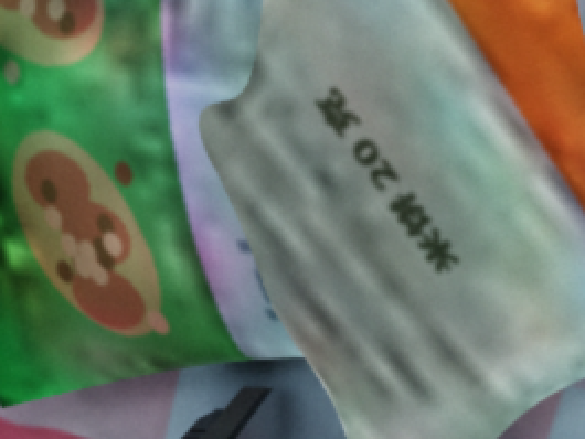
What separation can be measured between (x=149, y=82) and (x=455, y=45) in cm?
5.2

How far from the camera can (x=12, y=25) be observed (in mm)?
153

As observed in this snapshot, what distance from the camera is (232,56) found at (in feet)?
0.456

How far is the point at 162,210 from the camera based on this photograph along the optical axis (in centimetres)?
14.8

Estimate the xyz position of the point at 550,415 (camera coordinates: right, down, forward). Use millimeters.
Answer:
(56, 43, 167)

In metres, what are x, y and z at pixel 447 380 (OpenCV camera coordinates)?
(0.028, 0.029, 0.140)

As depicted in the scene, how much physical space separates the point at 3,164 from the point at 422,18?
0.081 m

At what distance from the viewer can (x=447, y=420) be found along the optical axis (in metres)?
0.147

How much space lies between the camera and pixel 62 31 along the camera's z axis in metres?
0.148

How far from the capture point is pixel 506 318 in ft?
0.443

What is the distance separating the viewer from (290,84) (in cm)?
13.3

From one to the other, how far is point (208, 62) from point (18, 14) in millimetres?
36

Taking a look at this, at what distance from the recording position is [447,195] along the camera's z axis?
0.131m
